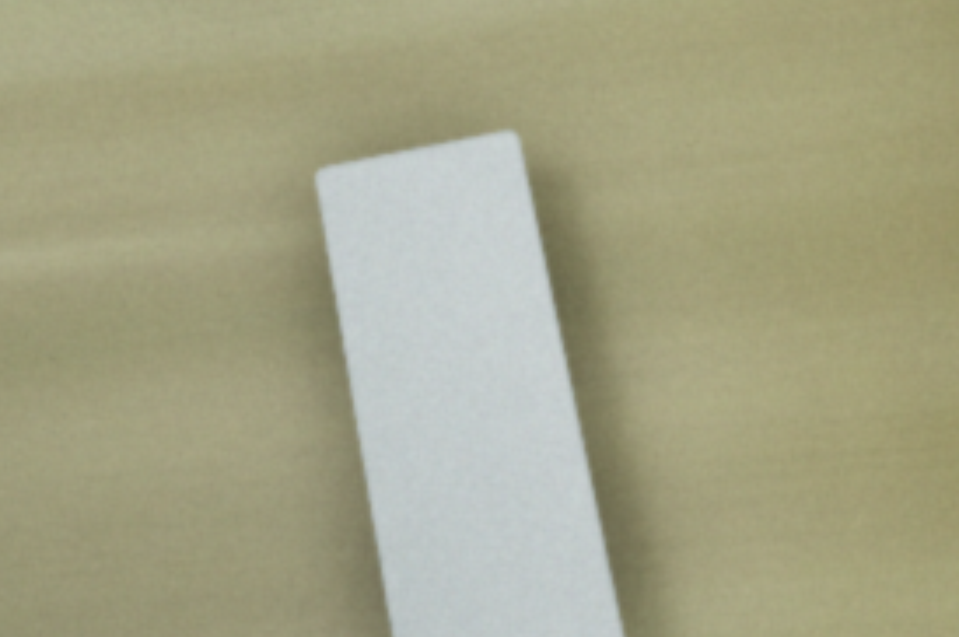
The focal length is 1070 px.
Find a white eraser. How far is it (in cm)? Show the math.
Location: (484, 579)
Edge pixels: (360, 440), (573, 397)
Apparent size = √((573 − 360)² + (440 − 397)²) = 217 px
Actual size ≈ 2.1 cm
Depth = focal length × actual size / apparent size = 1070 × 2.1 / 217 = 10.4 cm
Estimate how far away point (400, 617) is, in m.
0.101
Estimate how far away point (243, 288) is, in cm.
11.8
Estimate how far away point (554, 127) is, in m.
0.119
